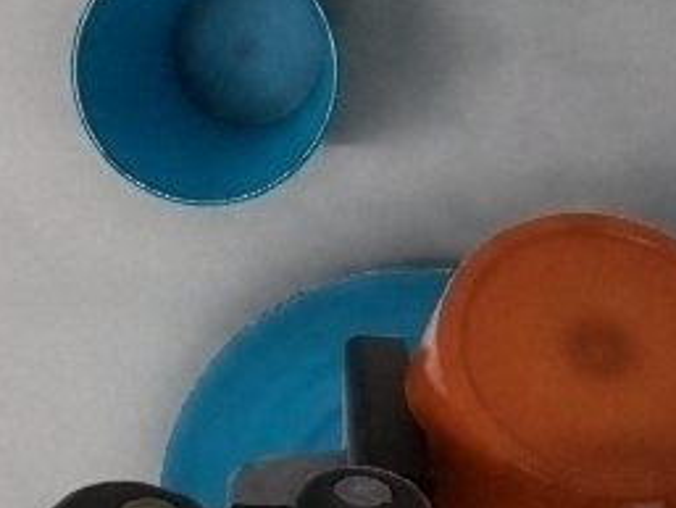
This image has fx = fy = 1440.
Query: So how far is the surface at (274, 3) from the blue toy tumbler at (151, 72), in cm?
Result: approx. 2.7 centimetres
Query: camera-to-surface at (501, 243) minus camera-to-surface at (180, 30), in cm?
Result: approx. -11.9 centimetres
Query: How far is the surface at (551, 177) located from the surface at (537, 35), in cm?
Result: approx. 2.6 centimetres
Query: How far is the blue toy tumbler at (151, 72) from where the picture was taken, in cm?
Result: approx. 25.1 centimetres
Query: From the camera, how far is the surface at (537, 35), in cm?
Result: approx. 26.2 centimetres
